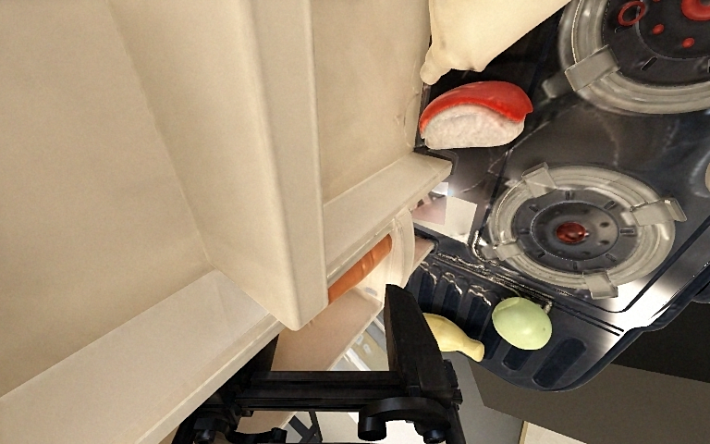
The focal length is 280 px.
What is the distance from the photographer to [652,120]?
0.416ft

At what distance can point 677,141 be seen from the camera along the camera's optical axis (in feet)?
0.411

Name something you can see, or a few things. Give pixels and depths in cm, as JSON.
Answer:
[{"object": "light green fruit", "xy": [527, 324], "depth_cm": 18.4}]

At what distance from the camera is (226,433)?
95 millimetres

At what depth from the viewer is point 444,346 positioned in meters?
0.245

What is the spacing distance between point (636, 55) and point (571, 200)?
7.0cm

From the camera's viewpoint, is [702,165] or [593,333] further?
[593,333]

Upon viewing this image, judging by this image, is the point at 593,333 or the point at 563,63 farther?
the point at 593,333

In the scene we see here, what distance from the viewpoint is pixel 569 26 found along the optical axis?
0.424ft

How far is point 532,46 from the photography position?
5.57 inches

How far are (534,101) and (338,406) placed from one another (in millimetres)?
174

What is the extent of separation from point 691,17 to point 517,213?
0.106 metres

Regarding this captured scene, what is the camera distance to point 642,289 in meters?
0.159

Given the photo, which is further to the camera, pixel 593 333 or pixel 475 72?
pixel 593 333

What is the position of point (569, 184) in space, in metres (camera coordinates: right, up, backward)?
(0.120, 0.021, -0.156)

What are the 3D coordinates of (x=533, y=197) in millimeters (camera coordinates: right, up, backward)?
(109, 15, -169)

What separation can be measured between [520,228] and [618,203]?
0.049 metres

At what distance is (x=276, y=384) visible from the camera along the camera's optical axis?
103 millimetres
